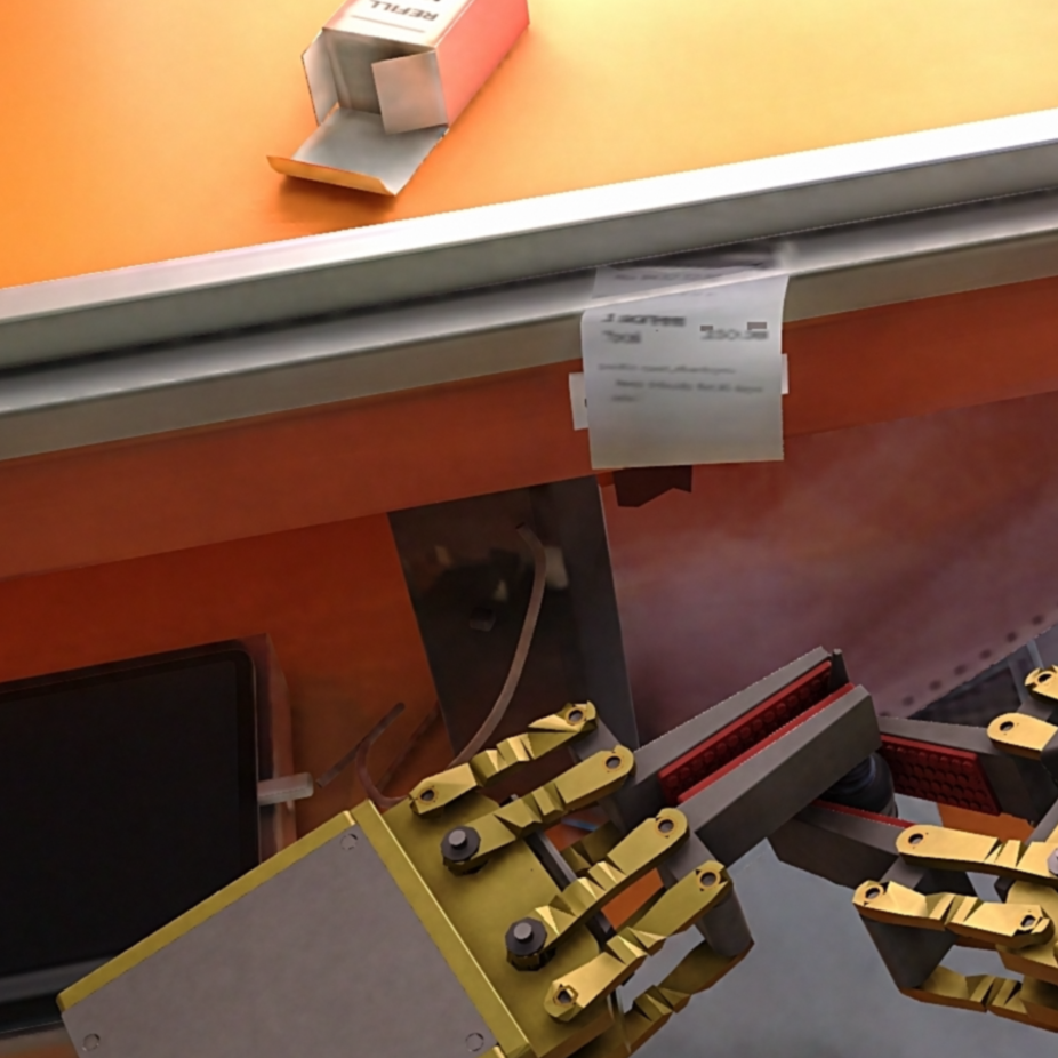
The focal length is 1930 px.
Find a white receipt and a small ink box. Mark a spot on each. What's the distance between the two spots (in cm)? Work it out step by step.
White receipt: pixel (676, 369), depth ≈ 53.7 cm
Small ink box: pixel (379, 53), depth ≈ 59.7 cm
Difference across the image ≈ 13.6 cm
Depth difference = 59.7 - 53.7 = 6.0 cm
Total distance = sqrt(difference across the image^2 + depth difference^2) = sqrt(13.6^2 + 6.0^2) = 14.9 cm
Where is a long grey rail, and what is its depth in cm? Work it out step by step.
Position in the image: (240, 275)
Edges: (497, 204), (510, 282)
Apparent span = sqrt((510 - 497)^2 + (282 - 204)^2) = 79 px
Physical span ≈ 2.2 cm
Depth = focal length * physical span / apparent span = 1930 * 2.2 / 79 = 53.7 cm
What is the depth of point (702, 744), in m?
0.505
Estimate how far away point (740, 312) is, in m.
0.540
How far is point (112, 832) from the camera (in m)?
0.749
